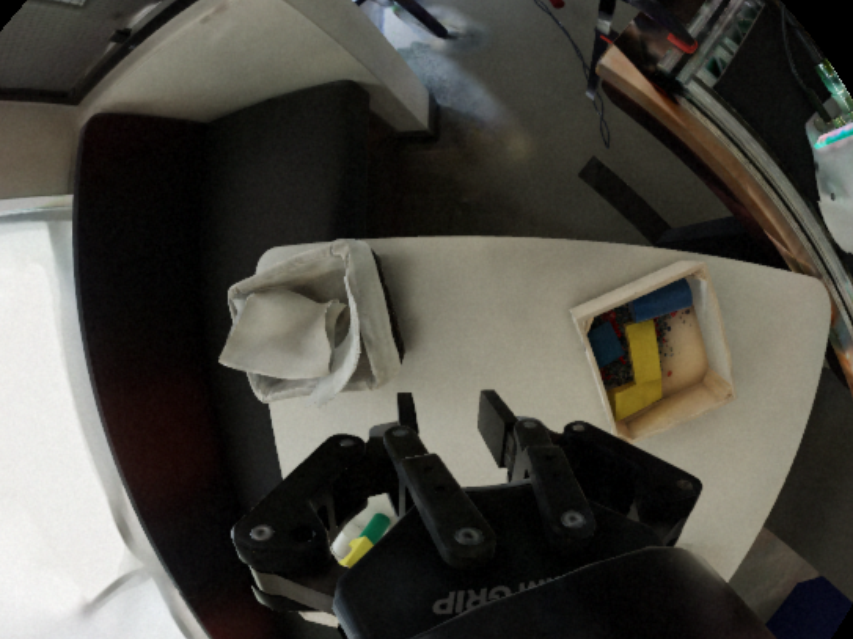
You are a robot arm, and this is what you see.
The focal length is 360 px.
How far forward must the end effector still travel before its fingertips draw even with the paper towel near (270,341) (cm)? 20.9cm
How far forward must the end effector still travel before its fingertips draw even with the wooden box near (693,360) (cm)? 9.1cm
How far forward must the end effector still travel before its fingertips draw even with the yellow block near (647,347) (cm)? 10.3cm
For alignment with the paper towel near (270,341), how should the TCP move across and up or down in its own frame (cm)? 15.0cm left and 1.4cm down
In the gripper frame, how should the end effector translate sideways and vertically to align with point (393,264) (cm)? 1.5cm left and 6.3cm up
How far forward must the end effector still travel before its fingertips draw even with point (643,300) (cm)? 9.6cm
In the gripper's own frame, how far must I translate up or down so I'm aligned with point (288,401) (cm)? 12.8cm down
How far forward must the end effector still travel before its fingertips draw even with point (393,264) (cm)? 23.9cm
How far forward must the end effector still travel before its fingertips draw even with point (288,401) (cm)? 31.1cm
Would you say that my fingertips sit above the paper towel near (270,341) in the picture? no
